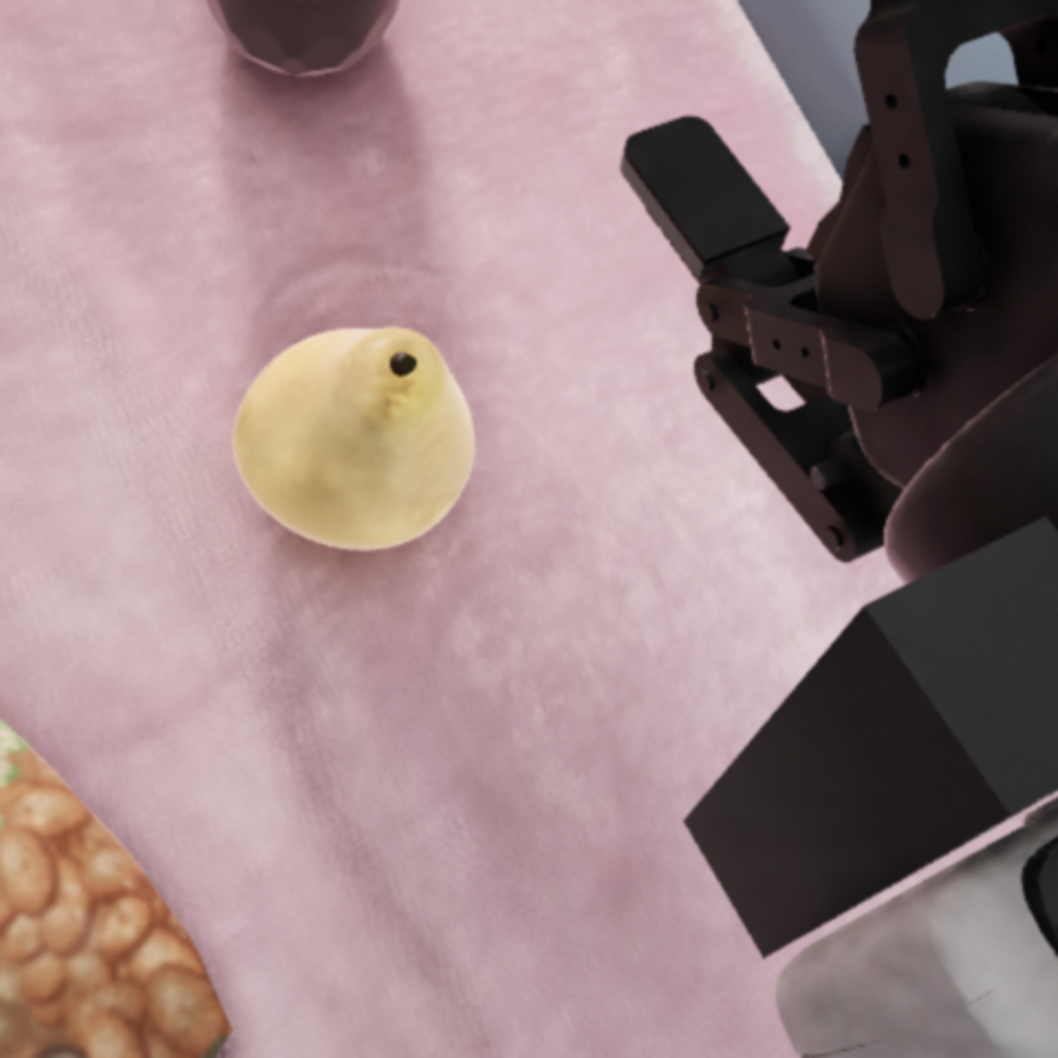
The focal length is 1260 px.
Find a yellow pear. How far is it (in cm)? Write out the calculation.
Location: (397, 468)
Edge pixels: (233, 444), (473, 433)
Size in pixels = √((473 - 233)² + (444 - 433)²) = 240 px
True size ≈ 7.4 cm
Distance = focal length × true size / size in pixels = 1260 × 7.4 / 240 = 38.9 cm
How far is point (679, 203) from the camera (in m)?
0.273
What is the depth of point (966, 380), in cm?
20.6
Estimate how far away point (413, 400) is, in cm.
35.3
